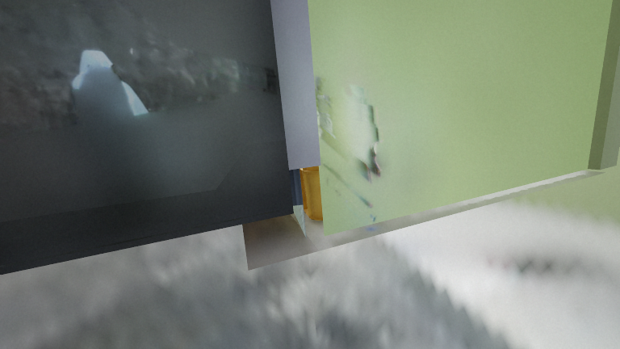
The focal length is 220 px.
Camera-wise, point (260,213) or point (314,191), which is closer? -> Point (260,213).
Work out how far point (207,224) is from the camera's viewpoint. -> 63.5 centimeters.
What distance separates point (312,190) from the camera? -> 97.1 centimeters.
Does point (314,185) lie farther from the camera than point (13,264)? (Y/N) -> Y.
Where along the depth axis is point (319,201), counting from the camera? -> 97.5 centimeters.
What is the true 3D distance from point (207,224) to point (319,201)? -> 47.9 centimeters.
